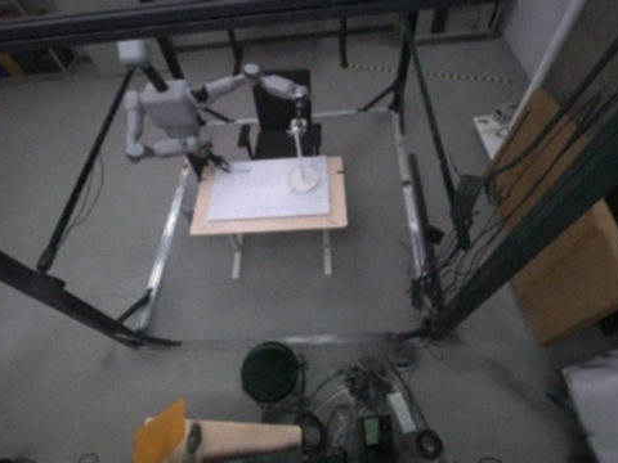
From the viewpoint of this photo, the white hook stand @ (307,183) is 2.2 meters away.
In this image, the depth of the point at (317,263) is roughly 2.6 meters.
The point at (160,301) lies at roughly 2.5 meters from the camera.
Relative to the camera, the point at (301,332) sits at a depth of 2.3 meters.
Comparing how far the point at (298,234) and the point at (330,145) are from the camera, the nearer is the point at (298,234).
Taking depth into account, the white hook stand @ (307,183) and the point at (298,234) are 0.6 meters apart.
